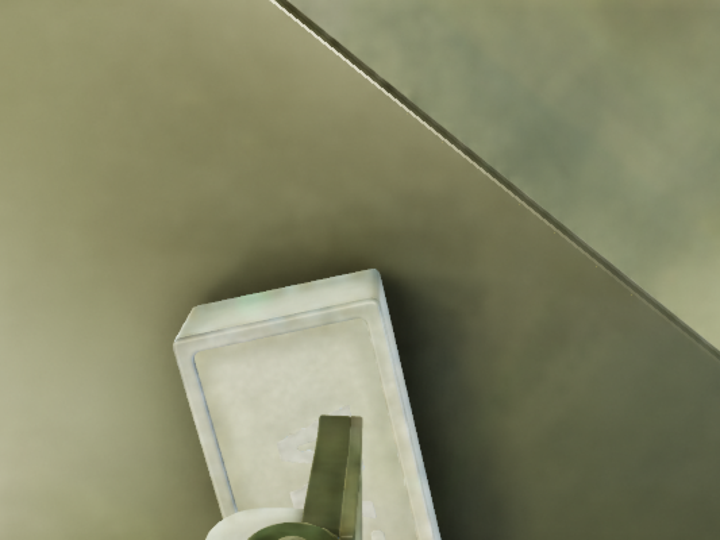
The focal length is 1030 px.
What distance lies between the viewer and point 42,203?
253 mm

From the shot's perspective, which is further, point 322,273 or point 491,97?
point 491,97

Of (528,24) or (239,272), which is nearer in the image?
(239,272)

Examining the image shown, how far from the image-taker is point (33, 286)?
25.9cm

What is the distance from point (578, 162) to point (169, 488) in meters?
0.772

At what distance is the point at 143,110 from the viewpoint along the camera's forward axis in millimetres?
247

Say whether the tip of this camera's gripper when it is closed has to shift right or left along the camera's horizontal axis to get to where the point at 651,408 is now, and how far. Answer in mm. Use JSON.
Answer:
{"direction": "right", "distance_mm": 42}

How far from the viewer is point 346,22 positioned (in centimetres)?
95.1

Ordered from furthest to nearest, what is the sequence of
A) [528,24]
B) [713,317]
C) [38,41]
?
[713,317] → [528,24] → [38,41]

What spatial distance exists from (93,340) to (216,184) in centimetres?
5.3

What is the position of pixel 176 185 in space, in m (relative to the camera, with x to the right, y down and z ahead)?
(-0.045, -0.021, 0.252)

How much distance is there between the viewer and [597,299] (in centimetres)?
25.8

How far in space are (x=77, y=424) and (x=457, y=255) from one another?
0.357 feet

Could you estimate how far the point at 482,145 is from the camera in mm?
980

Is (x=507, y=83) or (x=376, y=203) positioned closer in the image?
(x=376, y=203)

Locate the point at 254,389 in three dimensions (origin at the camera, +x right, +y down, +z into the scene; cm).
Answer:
(-2.4, 2.8, 23.8)

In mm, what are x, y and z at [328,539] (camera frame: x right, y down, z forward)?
(-4, 31, 118)

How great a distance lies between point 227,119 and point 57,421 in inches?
3.65

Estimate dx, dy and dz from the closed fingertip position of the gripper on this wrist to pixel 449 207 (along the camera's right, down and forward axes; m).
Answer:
(-0.012, -0.046, 0.084)

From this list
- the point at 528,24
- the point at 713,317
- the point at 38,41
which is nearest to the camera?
the point at 38,41

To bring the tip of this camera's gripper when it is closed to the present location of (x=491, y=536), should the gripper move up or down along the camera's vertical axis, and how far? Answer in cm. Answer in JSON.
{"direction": "down", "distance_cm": 4.1}

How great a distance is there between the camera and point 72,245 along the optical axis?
0.841 ft

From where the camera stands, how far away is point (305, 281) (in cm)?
25.8

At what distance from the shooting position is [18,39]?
0.796ft

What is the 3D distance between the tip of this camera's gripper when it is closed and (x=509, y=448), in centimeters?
10.3

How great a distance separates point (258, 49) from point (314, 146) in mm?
26

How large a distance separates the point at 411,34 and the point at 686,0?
0.254 m
